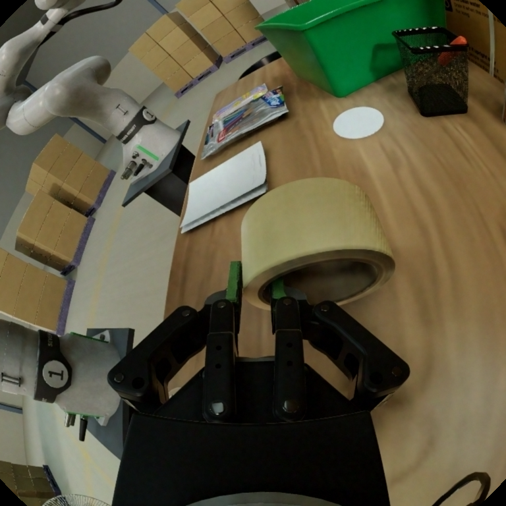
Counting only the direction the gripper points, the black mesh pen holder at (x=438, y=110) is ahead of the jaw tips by 0.129m.
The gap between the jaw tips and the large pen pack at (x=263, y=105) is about 0.359m.
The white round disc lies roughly 0.252m from the fingertips.
